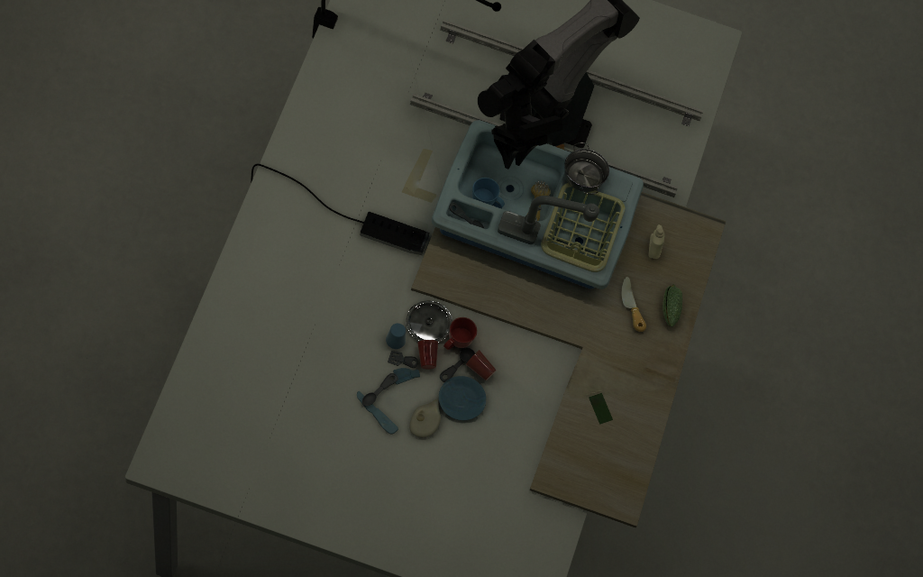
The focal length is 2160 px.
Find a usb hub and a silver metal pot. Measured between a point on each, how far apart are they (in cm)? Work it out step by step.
Usb hub: at (416, 237), depth ≈ 462.7 cm
Silver metal pot: at (587, 177), depth ≈ 463.4 cm
Difference in the image plane ≈ 38.9 cm
Depth difference = 463.4 - 462.7 = 0.7 cm
Distance = √(difference in the image plane² + depth difference²) = √(38.9² + 0.7²) = 38.9 cm
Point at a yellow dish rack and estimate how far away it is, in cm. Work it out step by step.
Position in the image: (571, 259)
Edges: (550, 216), (615, 238)
Span in the image = √((615 - 550)² + (238 - 216)²) = 69 px
Physical span ≈ 14.5 cm
Distance = focal length · physical span / span in the image = 2160 · 14.5 / 69 = 453.9 cm
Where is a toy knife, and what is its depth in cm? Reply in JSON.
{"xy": [627, 291], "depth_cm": 462.6}
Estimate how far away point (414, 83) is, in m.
4.80
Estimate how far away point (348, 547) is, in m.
4.33
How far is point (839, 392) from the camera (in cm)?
541.9
